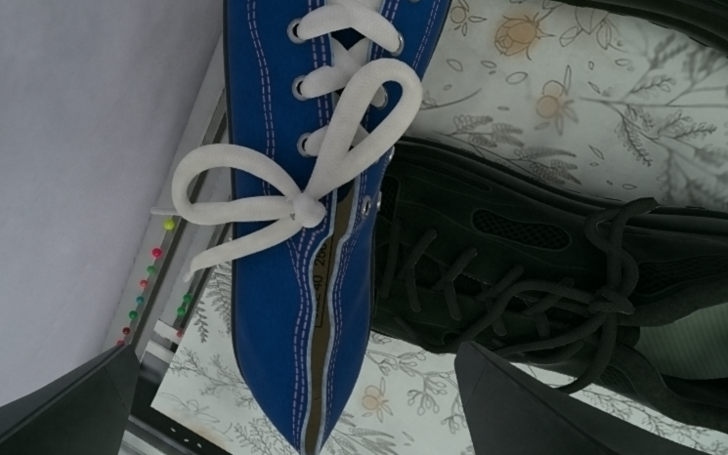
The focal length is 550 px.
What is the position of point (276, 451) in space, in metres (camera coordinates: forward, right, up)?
(0.372, -0.061, -0.156)

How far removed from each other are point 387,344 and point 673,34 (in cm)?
21.4

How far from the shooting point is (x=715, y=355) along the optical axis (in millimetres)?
259

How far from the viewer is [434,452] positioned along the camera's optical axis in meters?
0.350

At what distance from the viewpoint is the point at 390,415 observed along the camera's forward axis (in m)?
0.349

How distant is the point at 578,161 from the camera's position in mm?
292

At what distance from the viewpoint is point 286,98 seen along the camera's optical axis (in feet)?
0.618

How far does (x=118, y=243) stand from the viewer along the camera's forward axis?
357mm

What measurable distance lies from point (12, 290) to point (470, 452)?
0.280 meters

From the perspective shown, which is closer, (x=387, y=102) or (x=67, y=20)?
(x=387, y=102)

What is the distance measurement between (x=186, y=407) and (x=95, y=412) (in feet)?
0.924

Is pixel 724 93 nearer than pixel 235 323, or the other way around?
pixel 235 323

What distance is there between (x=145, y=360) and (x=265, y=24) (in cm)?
28.5

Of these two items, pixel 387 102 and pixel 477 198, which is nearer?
pixel 387 102

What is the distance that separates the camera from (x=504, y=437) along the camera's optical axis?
0.389 ft

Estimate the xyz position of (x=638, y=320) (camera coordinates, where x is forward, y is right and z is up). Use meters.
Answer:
(0.210, 0.101, -0.035)

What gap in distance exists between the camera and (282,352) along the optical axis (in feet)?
0.688

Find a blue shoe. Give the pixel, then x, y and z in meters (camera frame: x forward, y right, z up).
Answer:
(354, 65), at (0.182, -0.004, 0.052)
